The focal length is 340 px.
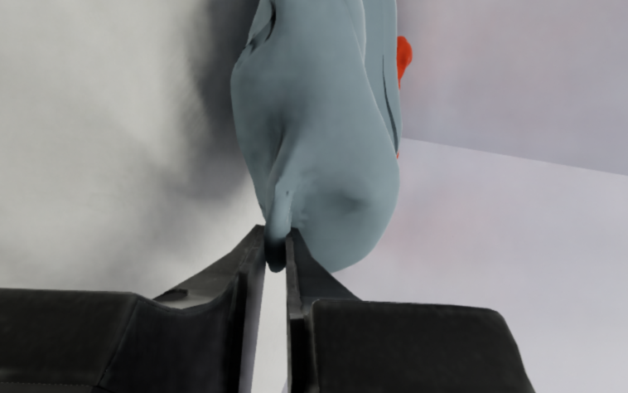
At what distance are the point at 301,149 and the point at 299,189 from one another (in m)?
0.016

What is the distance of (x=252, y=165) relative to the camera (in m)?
0.195

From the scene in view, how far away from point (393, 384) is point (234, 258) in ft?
0.255

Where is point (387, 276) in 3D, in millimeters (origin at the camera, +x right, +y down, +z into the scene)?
(153, 173, 748)

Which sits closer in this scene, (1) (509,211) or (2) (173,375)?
(2) (173,375)

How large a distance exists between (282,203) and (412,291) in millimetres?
663

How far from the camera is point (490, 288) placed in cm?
71.3

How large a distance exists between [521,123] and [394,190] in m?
0.768

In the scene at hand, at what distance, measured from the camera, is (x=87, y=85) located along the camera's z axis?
0.139 meters

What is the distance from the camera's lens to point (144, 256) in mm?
195

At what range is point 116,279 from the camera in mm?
179

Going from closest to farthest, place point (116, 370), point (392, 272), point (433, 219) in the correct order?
1. point (116, 370)
2. point (392, 272)
3. point (433, 219)

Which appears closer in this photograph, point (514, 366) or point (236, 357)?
point (514, 366)

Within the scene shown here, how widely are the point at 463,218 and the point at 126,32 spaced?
2.560ft

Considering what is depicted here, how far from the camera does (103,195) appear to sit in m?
0.159

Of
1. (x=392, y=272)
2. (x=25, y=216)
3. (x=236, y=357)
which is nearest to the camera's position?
(x=236, y=357)

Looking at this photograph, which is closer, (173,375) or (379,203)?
(173,375)

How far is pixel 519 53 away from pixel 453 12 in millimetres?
141

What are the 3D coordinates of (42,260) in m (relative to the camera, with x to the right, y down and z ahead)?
(-0.120, 0.028, 0.137)

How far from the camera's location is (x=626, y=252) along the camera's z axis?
718mm

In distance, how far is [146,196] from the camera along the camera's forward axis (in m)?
0.186

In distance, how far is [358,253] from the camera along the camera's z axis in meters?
0.162

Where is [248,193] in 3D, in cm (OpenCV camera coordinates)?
(-6.1, -0.2, 30.0)
